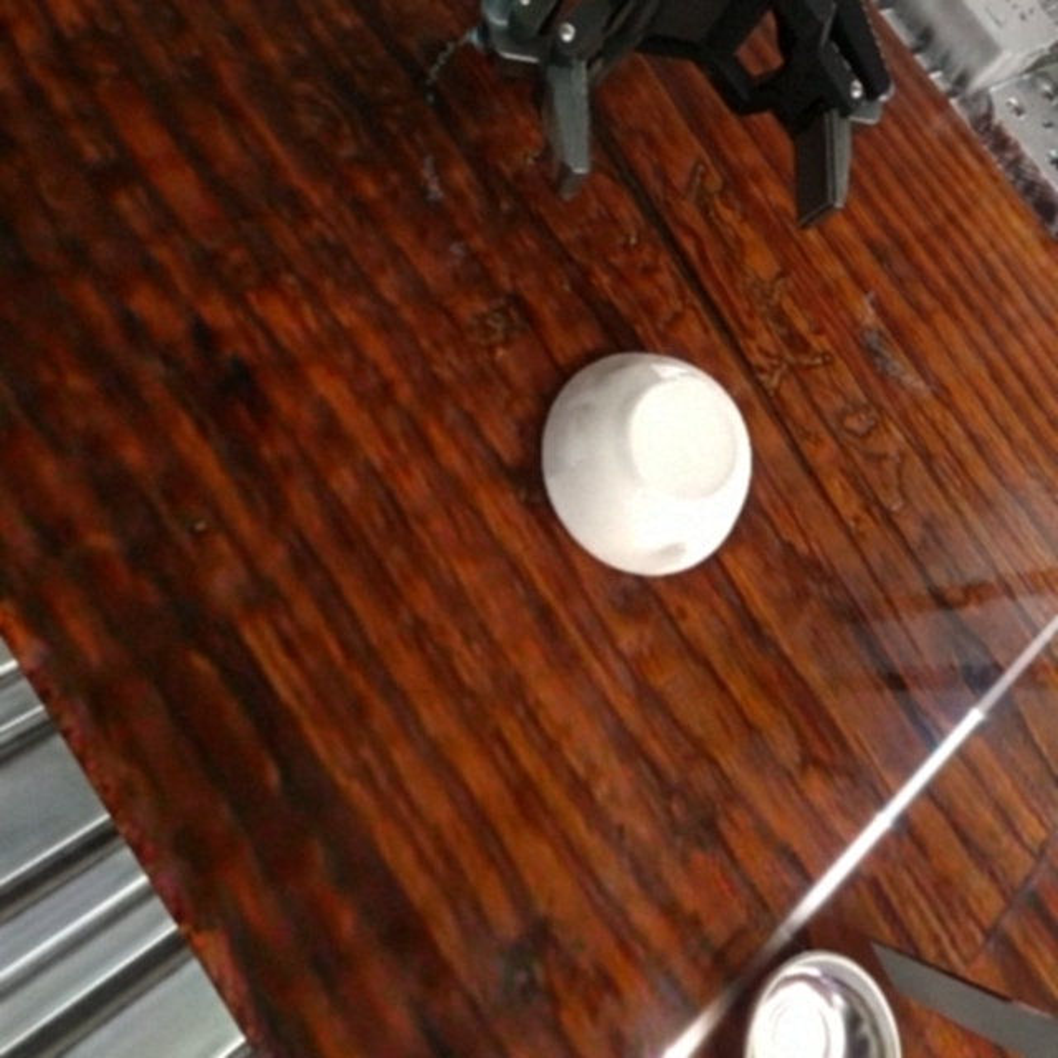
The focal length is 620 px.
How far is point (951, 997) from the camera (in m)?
0.22
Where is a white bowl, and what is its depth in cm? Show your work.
Pixel: (668, 501)
Edges: (646, 353), (646, 574)
Span in pixels = 574 − 353 = 221 px
Physical span ≈ 9.2 cm
Distance from the camera = focal length × physical span ÷ span in pixels = 620 × 9.2 ÷ 221 = 25.8 cm
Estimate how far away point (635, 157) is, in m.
0.33
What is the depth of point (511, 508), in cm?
25.4
